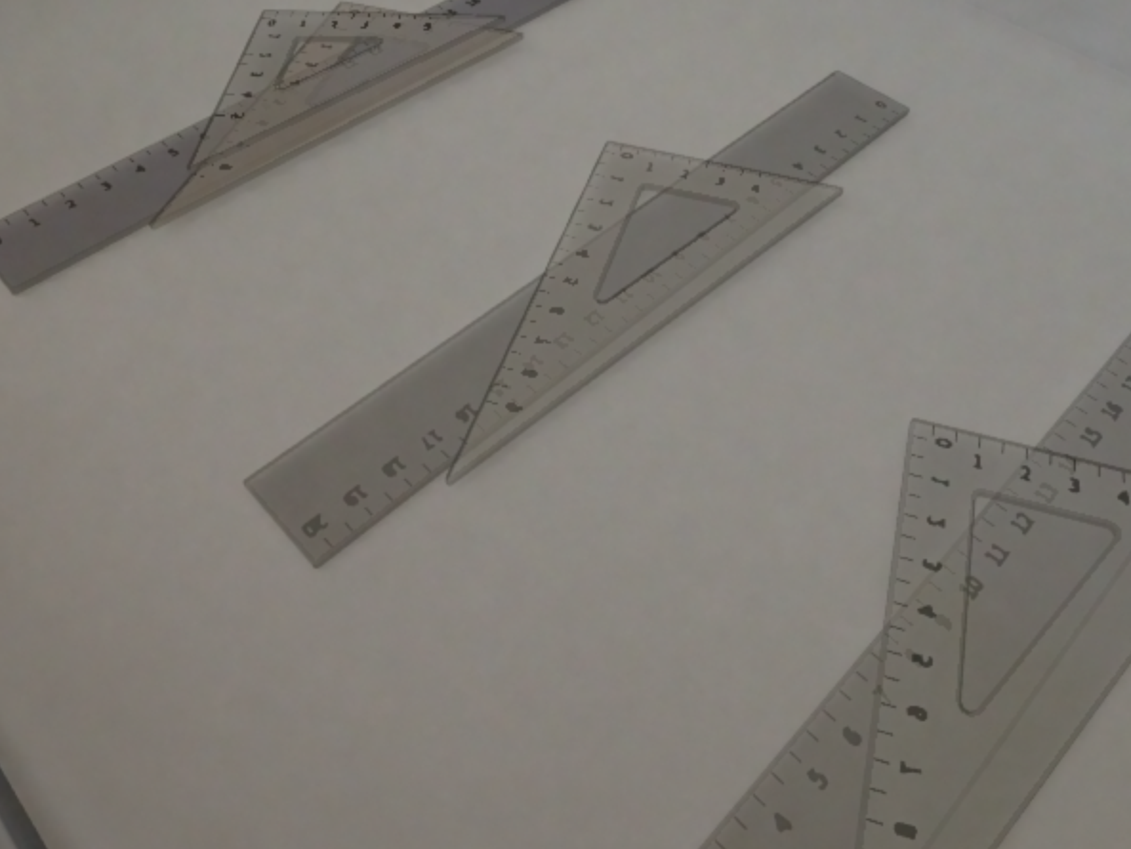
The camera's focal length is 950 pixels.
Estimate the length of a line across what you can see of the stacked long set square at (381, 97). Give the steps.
Physical size ≈ 12.0 cm
Edges: (160, 208), (514, 31)
Apparent size = √((514 − 160)² + (208 − 31)²) = 396 px
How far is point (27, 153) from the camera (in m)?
0.273
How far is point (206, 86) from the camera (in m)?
0.294
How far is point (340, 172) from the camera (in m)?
0.269
